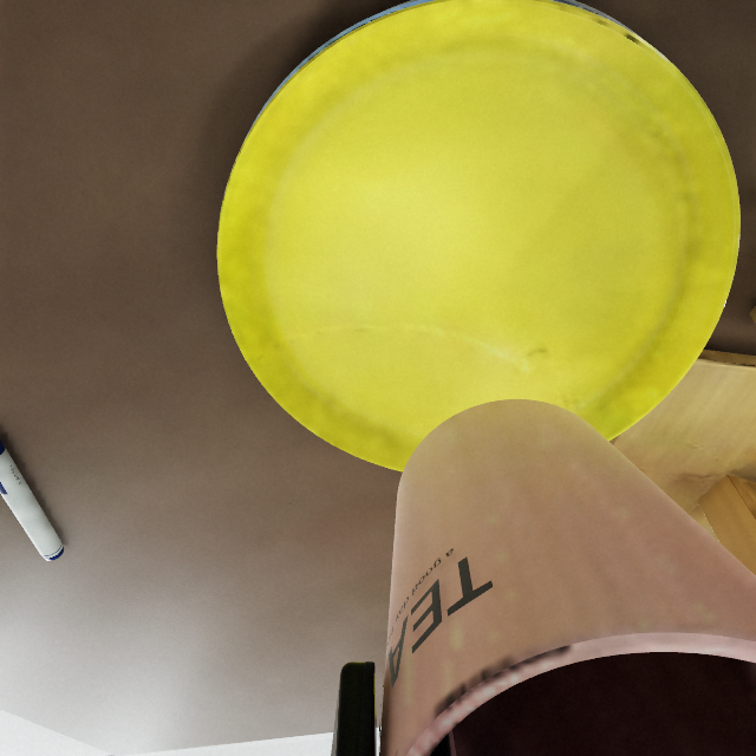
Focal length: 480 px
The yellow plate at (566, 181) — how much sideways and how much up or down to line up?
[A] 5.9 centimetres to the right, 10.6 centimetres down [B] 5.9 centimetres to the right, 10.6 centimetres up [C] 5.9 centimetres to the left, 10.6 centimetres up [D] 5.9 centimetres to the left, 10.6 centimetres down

B

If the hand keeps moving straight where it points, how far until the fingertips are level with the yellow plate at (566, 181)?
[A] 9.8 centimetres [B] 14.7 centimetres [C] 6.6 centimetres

A

